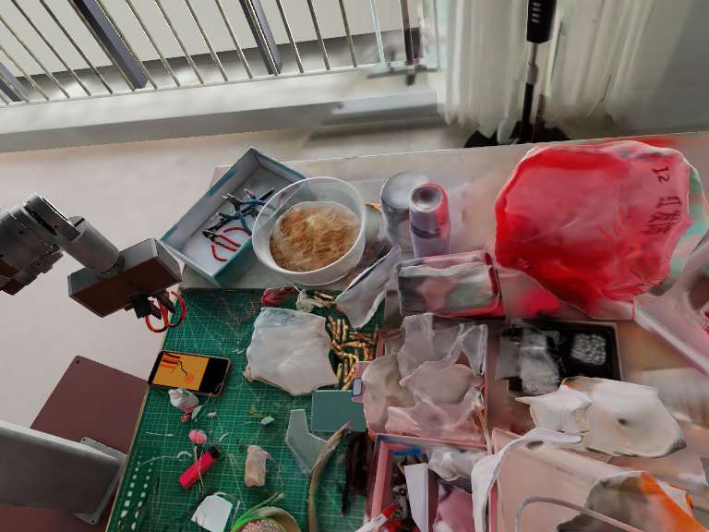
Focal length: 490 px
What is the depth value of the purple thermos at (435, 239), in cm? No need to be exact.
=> 81 centimetres
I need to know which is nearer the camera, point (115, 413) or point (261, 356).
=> point (261, 356)
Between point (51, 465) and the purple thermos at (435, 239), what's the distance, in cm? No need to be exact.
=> 101 centimetres
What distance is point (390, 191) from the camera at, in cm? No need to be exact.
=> 91 centimetres
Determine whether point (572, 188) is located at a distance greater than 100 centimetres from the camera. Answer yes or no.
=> no
